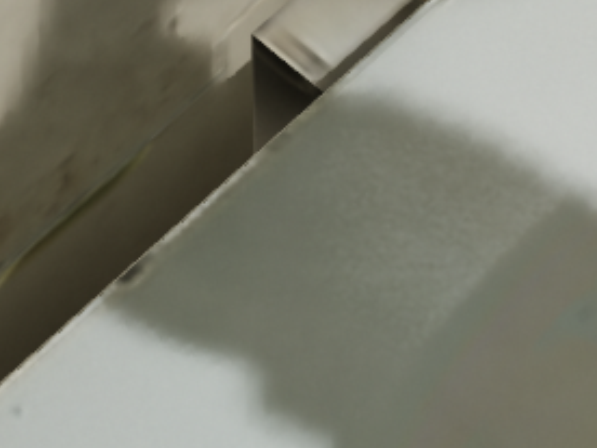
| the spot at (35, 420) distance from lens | 0.69 metres |
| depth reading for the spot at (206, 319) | 0.71 metres |
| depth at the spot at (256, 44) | 0.77 metres |
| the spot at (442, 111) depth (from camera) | 0.74 metres |
